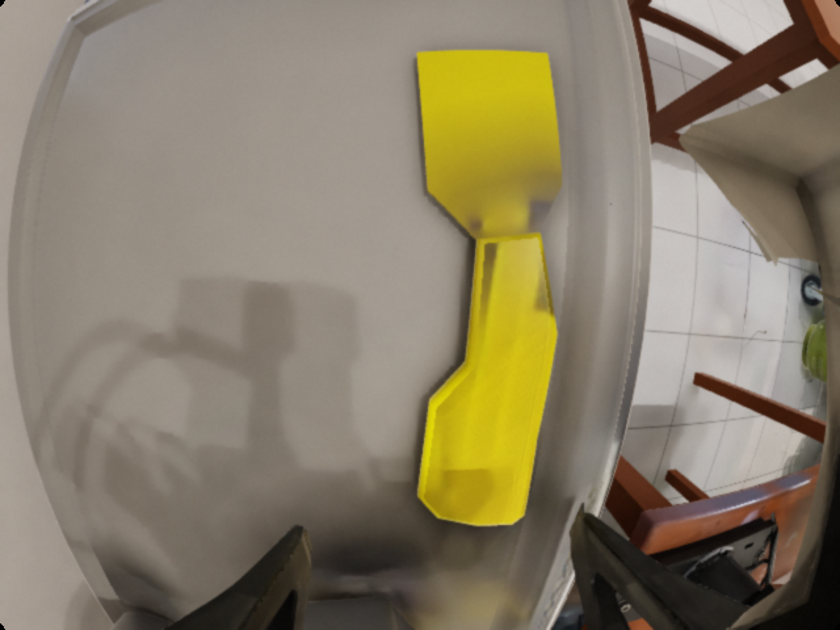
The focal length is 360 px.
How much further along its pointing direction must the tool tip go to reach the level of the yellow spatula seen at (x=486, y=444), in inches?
~1.7 inches
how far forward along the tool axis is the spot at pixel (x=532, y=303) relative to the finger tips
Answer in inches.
~2.2 inches
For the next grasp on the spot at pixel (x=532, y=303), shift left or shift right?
Right
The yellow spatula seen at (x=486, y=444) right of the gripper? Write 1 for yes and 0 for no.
1
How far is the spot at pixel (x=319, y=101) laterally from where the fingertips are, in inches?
Left by 1.9 inches
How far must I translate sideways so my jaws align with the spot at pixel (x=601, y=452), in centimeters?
Right by 7.1 centimeters
